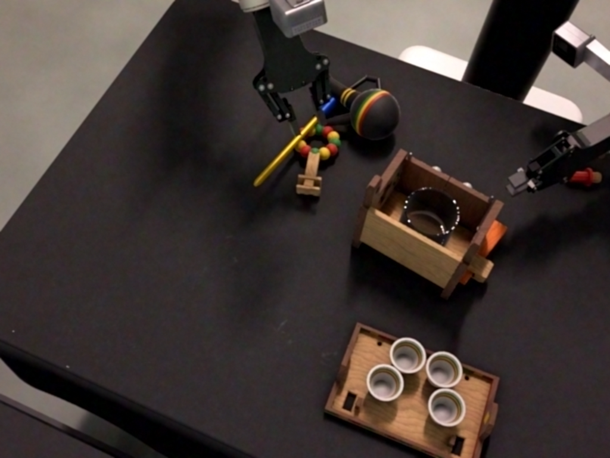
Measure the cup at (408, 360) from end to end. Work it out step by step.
Actual span: about 3.9 cm
Endpoints: (408, 338), (408, 373)
Span in the image = 373 - 338 = 35 px
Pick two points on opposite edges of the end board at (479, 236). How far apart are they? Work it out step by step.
Actual span: about 13.4 cm
Endpoints: (444, 298), (500, 201)
Span in the image = sqrt((500 - 444)^2 + (298 - 201)^2) = 112 px
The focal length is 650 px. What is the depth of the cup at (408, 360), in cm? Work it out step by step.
Distance = focal length * actual span / span in the image = 650 * 3.9 / 35 = 72.4 cm
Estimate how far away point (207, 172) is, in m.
0.866
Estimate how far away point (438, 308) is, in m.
0.791
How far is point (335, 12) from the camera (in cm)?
206.1
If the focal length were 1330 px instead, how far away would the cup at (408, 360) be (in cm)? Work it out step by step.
Distance = focal length * actual span / span in the image = 1330 * 3.9 / 35 = 148.2 cm
